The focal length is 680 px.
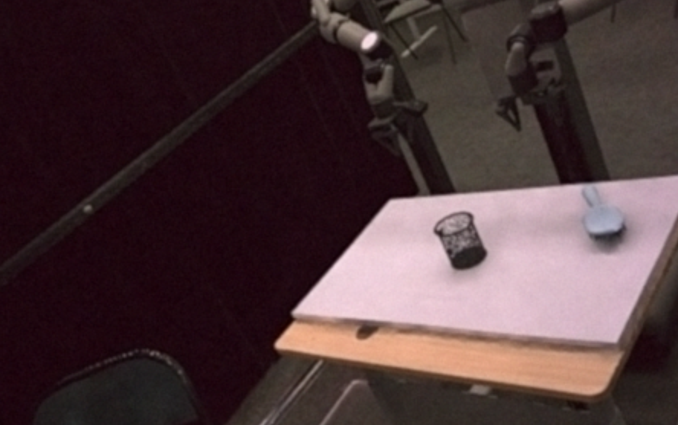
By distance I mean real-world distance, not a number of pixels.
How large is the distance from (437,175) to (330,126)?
0.523 meters

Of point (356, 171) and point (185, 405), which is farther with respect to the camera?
point (356, 171)

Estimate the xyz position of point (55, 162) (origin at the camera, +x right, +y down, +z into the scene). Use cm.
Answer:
(-88.4, -15.5, 208.2)

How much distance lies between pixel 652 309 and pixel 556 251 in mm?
553

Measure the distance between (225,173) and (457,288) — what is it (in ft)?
4.141

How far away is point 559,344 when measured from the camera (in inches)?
48.51

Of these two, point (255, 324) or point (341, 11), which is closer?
point (341, 11)

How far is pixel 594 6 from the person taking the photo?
4.418 feet

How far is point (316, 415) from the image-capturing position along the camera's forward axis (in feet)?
7.665

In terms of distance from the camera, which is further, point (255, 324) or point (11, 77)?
point (255, 324)

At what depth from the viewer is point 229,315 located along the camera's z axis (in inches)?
96.66

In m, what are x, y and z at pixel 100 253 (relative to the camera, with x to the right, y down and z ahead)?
(-0.760, 0.129, 2.117)

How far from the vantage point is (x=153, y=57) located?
2328 mm

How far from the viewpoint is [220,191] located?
2.508 m

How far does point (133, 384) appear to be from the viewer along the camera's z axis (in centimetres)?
160.3

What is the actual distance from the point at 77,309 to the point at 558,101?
151.6 cm

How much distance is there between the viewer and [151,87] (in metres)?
2.337
